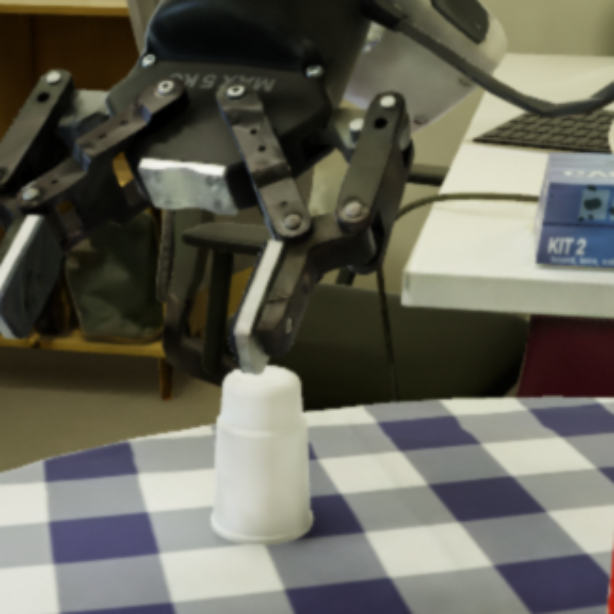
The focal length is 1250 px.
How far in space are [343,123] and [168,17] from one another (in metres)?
0.073

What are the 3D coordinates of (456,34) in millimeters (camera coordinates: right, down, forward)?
(57, -104, 475)

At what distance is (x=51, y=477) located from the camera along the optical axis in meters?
0.595

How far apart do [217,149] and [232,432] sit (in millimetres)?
151

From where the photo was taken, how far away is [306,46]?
1.403 ft

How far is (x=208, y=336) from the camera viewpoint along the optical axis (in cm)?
170.2

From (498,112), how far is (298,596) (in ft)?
4.718

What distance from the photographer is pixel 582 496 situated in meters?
0.580

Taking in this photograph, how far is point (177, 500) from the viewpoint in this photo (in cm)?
57.3

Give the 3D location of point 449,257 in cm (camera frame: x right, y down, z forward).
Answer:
(11.6, -4.1, 101.2)

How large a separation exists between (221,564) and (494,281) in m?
0.496

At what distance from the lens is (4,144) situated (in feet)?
1.425

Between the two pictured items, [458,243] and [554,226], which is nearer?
[554,226]

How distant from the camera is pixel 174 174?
0.417 metres

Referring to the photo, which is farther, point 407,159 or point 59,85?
point 59,85

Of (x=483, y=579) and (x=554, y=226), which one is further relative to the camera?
(x=554, y=226)

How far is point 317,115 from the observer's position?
0.417m
